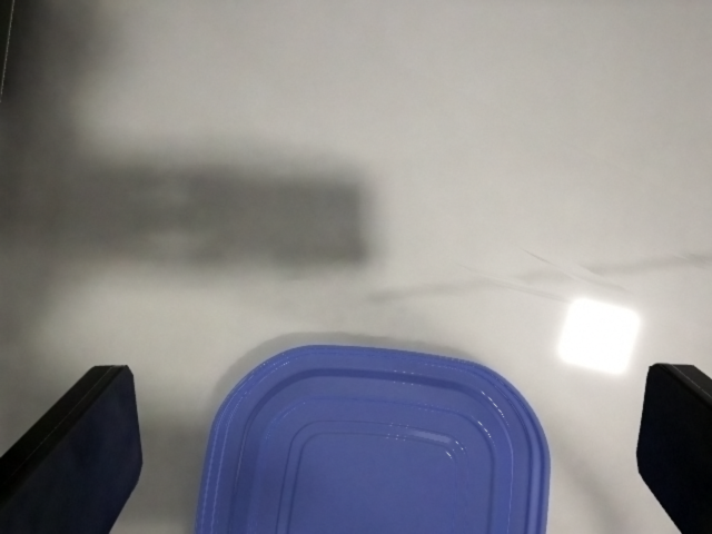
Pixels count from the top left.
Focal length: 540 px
Can you tell if the surface at x=199, y=190 is more than 30 centimeters away from the camera? No.
Would you say the surface at x=648, y=379 or the surface at x=166, y=21 is farther from the camera? The surface at x=166, y=21.
From the surface at x=462, y=46, how far is the surface at x=272, y=248? Report lengths in cm. Approximately 9.1 centimeters.
Give the depth of the surface at x=272, y=248 relative to the camera. Report lengths in cm. Approximately 18.2 centimeters.
How far is the surface at x=631, y=130 from me, looking through this camera? Report lengths in cm. Approximately 17.9 centimeters.
What's the as-the-crow-flies distance from the surface at x=648, y=379 to the surface at x=166, y=21? Report lengths in cm. Approximately 17.0 centimeters.
Find the distance between the surface at x=462, y=46 and the camera. Report lengths in cm. Approximately 17.5 centimeters.
Straight-line distance, the surface at x=631, y=130 to the surface at x=413, y=328? Report lengths in cm. Approximately 9.8 centimeters.
